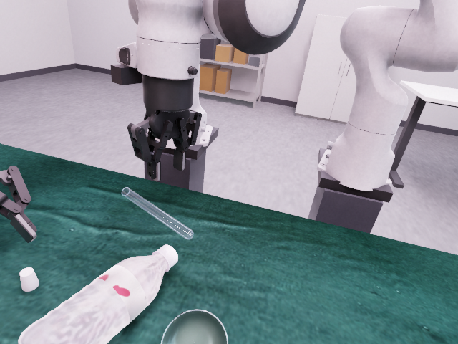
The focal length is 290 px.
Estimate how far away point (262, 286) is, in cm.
44.1
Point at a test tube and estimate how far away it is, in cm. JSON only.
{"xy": [179, 228], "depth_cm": 51.0}
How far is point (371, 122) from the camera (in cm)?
64.4
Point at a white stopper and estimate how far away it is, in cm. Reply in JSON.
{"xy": [28, 279], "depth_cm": 38.2}
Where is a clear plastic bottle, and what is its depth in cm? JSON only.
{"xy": [115, 298], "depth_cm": 32.7}
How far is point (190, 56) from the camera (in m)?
0.392
